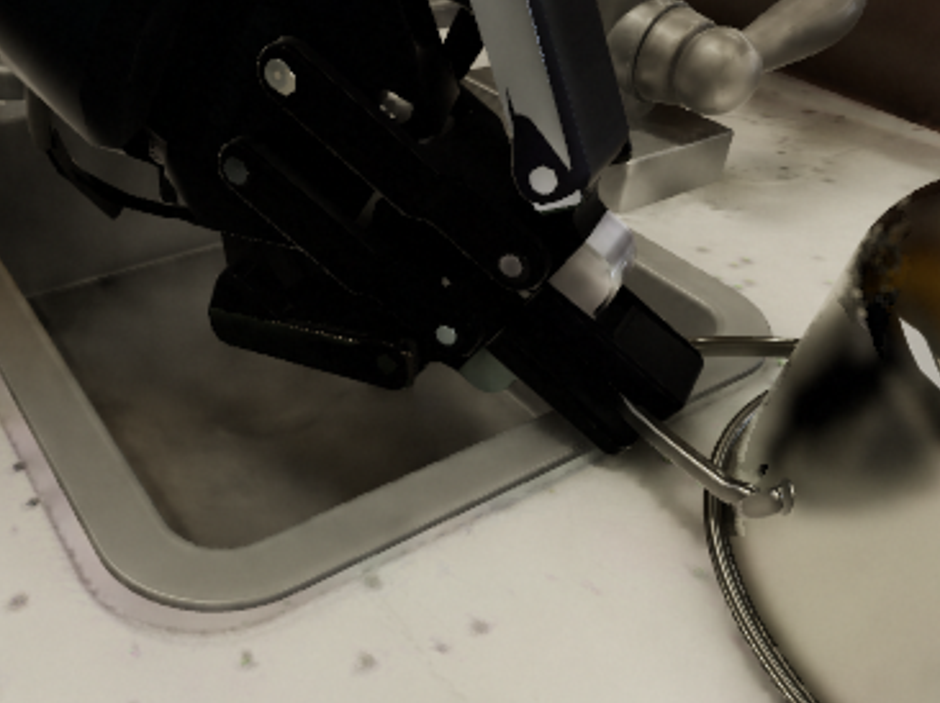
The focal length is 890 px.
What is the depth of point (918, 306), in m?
0.128
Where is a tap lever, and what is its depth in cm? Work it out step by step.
Position in the image: (687, 67)
Endpoints: (634, 74), (850, 30)
Size in the image = √((850 - 634)² + (74 - 30)²) = 220 px
Real size ≈ 7.1 cm
Distance = focal length · real size / size in the image = 890 · 7.1 / 220 = 28.7 cm
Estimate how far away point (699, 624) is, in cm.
16.6
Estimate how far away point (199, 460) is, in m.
0.290
